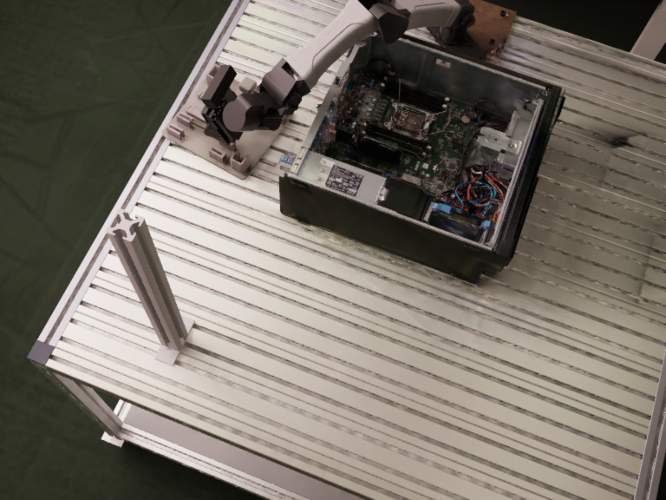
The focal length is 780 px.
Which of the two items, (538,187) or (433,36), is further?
(433,36)

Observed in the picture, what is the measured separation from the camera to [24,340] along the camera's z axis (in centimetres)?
237.9

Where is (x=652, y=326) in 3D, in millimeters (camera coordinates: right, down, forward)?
(652, 157, 1602)

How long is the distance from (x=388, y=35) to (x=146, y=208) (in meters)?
0.619

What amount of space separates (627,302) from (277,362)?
730 millimetres

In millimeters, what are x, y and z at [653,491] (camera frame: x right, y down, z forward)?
(598, 451, 1464)

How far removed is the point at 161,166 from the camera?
5.582 ft

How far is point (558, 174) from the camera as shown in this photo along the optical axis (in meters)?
1.742

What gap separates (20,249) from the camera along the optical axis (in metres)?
2.501

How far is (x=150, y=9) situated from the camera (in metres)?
2.925

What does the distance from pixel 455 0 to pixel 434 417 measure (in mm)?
903

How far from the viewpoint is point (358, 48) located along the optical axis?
1662 mm

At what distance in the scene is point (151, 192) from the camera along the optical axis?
168.8cm

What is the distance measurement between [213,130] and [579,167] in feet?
2.659

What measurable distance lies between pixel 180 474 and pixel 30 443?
0.443m

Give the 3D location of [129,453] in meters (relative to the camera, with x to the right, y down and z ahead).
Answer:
(-0.585, 0.585, 2.256)

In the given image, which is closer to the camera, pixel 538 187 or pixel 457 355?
pixel 457 355

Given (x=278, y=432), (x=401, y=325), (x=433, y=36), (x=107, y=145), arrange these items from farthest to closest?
(x=107, y=145) → (x=433, y=36) → (x=401, y=325) → (x=278, y=432)

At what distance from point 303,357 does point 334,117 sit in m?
0.508

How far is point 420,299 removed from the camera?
1602 mm

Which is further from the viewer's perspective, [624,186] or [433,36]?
[433,36]

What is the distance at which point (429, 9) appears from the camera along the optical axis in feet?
5.374

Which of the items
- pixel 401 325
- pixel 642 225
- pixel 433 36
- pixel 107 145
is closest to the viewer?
pixel 401 325
